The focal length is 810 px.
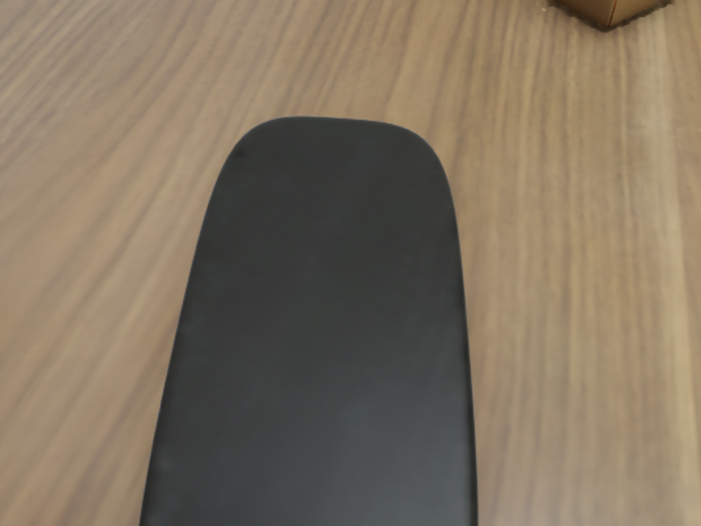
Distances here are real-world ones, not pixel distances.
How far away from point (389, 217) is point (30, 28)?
19.8cm

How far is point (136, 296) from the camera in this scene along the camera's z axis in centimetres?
21.8

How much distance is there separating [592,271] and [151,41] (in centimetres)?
18.6

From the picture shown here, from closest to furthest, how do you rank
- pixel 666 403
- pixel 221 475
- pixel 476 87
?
1. pixel 221 475
2. pixel 666 403
3. pixel 476 87

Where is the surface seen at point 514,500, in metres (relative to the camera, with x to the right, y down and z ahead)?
(0.036, 0.052, 0.178)

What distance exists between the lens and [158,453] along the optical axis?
149 mm

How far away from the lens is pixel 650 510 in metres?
0.177

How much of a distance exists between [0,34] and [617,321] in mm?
247

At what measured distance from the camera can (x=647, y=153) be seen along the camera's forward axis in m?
0.266

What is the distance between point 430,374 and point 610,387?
2.51 inches

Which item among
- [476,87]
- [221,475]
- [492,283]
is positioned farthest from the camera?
[476,87]

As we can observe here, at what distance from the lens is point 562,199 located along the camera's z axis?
0.249 metres

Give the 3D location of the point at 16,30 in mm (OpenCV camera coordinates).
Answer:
(-128, -89, 312)

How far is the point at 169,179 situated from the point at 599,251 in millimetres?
131

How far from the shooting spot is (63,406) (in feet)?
0.634

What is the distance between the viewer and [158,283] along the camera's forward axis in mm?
222

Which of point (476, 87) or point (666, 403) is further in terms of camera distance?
point (476, 87)

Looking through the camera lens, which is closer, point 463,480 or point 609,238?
point 463,480

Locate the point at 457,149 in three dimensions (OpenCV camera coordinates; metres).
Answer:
(0.035, -0.037, 0.266)

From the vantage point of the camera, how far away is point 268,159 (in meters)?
0.207

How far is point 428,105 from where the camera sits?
283 millimetres

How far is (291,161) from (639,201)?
113 millimetres

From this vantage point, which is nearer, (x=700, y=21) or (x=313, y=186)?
(x=313, y=186)
